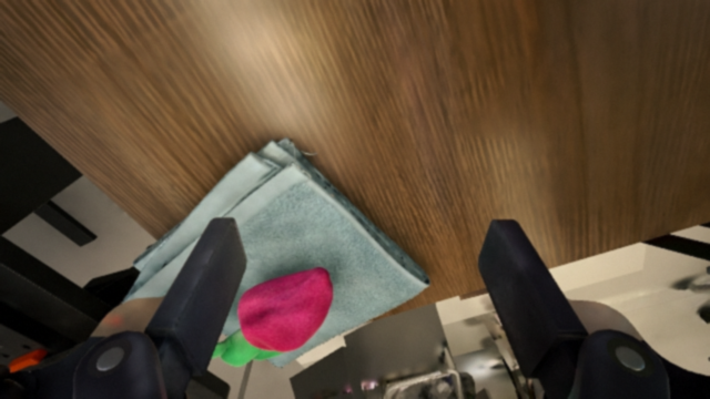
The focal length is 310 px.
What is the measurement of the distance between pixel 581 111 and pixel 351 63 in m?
0.14

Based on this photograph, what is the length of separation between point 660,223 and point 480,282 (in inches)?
5.48

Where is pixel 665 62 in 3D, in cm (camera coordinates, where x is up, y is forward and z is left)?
(7.6, 17.1, -17.1)

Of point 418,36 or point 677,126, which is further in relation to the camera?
point 677,126

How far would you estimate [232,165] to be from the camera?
20.1 centimetres

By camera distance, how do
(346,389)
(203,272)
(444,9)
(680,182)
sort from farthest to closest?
(346,389) → (680,182) → (444,9) → (203,272)

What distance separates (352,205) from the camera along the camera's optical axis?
0.22 m

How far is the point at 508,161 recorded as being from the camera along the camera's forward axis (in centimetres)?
20.4

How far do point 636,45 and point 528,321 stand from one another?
181 millimetres

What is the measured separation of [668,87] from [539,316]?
0.654ft

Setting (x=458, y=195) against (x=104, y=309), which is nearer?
(x=458, y=195)

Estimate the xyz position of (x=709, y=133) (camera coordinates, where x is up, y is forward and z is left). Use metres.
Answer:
(0.042, 0.195, -0.224)

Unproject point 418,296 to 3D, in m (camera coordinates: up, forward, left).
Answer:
(-0.088, 0.280, -0.058)

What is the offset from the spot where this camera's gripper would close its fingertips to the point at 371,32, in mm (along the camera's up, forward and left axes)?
(94, 53, -5)

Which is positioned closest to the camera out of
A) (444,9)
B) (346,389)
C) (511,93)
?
(444,9)

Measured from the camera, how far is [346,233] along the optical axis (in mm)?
210

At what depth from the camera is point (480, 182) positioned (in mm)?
213

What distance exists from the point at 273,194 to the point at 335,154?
0.152 ft

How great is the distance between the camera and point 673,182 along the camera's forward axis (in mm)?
216

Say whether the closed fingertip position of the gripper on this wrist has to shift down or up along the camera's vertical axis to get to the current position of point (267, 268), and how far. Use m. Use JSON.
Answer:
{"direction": "down", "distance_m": 0.044}

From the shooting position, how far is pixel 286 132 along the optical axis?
189mm

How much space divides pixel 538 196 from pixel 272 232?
189mm

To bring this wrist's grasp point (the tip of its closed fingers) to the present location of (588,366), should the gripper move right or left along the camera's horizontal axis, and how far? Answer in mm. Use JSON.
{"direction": "right", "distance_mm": 37}

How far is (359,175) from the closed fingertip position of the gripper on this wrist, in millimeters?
103

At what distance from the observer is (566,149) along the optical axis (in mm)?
199

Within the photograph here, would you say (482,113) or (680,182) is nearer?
(482,113)

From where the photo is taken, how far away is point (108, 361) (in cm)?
5.4
